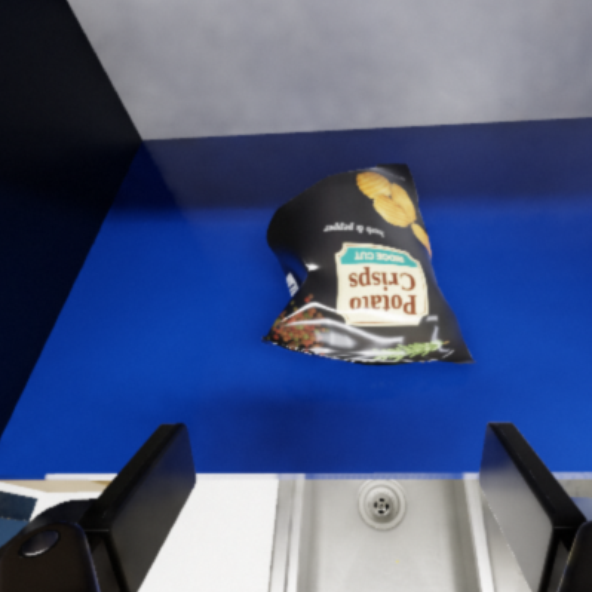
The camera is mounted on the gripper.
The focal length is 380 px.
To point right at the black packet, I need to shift 23 millimetres right and 32 millimetres up.
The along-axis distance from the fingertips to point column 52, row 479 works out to 83 millimetres.
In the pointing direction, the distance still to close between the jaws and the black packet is 112 millimetres.
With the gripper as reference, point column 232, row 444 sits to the left.
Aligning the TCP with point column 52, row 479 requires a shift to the left.
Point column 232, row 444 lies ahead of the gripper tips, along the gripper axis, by 81 millimetres.
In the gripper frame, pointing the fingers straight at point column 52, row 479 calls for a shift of 179 millimetres left and 90 millimetres down.
